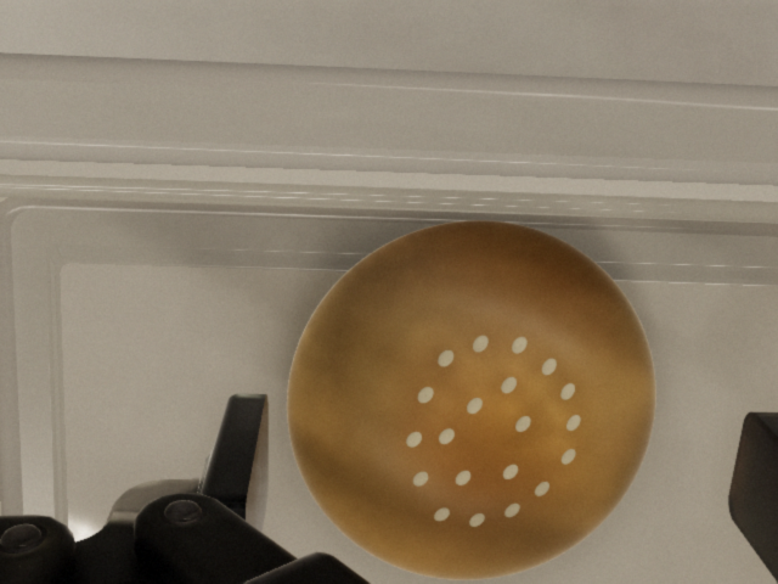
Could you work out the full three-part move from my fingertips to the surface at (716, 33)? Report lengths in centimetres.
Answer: Move 4.3 cm to the right, 7.0 cm up and 1.9 cm forward.
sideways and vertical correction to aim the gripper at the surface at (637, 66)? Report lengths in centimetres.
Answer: 2.8 cm to the right and 6.4 cm up should do it.
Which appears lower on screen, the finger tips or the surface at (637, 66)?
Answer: The finger tips are lower in the frame.
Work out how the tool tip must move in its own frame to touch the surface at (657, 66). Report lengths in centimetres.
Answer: It needs 3.2 cm to the right, 6.4 cm up and 1.9 cm forward.
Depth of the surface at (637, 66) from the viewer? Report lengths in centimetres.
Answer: The camera is 17.3 cm from the surface at (637, 66).
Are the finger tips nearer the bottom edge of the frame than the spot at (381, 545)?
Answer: No.
